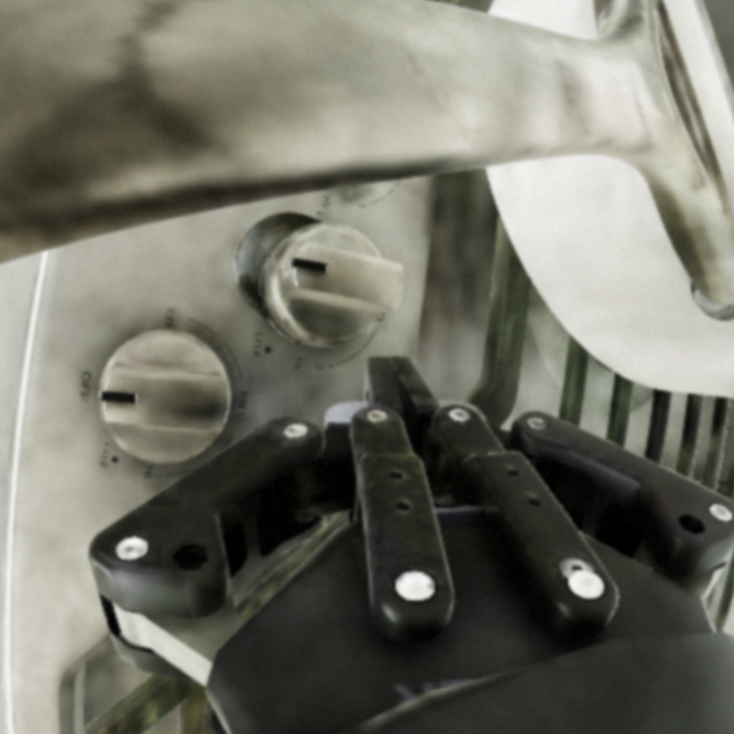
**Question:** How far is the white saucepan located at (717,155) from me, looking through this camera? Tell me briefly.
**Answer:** About 10.8 centimeters.

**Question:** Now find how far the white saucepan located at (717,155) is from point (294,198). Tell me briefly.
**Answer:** Close to 14.6 centimeters.

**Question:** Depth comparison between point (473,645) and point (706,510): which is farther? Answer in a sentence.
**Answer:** The more distant is point (706,510).

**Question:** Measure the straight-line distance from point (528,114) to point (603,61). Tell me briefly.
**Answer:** 3.1 centimeters

